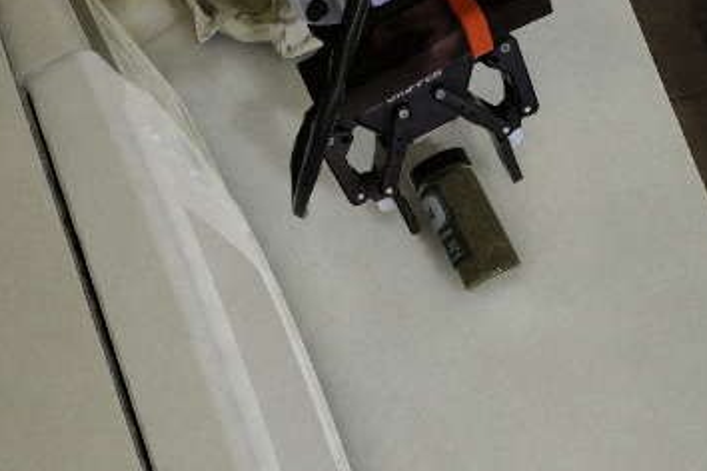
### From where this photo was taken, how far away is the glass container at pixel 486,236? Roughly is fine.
66 centimeters

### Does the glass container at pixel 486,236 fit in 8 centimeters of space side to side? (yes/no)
yes

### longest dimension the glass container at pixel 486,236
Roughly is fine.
9 centimeters

